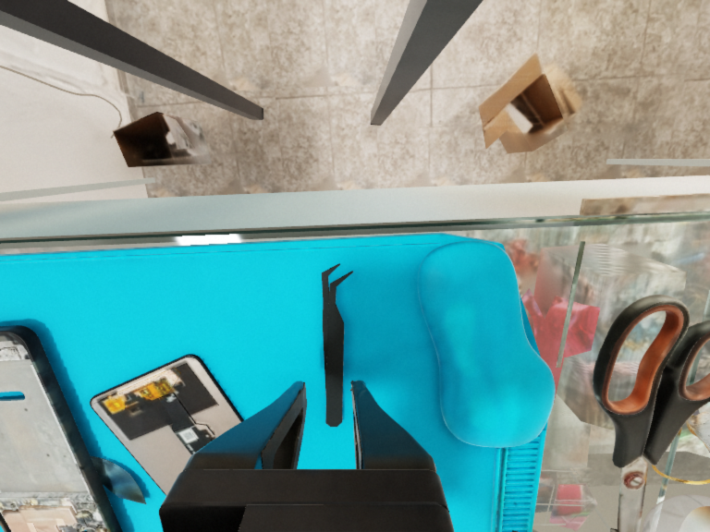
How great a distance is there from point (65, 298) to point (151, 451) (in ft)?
0.332

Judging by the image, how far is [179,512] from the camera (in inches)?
3.11

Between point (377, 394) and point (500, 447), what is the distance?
84 millimetres

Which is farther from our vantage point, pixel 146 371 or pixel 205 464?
pixel 146 371

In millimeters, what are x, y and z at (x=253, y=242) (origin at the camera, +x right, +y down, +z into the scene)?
(-50, -12, 169)

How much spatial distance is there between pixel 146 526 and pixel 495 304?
0.264 meters

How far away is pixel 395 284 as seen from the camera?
0.173 m

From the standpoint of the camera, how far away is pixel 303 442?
0.203 m

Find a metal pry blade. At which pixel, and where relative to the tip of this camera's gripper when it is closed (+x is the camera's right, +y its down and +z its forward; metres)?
(108, 477), offset (-0.139, 0.069, 0.043)

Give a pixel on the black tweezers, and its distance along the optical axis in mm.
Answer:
[332, 394], 190 mm

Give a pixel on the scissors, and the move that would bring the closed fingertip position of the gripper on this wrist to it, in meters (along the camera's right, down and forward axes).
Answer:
(659, 423), offset (0.186, 0.029, 0.028)

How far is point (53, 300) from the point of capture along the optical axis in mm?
175

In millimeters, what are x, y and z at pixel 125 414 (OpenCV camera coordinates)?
(-131, 85, 194)

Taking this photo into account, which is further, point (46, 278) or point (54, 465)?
point (54, 465)

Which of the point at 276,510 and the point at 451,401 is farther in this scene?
the point at 451,401

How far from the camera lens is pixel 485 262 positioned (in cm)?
16.3

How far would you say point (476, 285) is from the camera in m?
0.165

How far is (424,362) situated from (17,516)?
26.8 cm

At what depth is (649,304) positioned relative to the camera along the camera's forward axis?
172 mm

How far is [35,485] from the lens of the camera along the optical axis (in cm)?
20.8
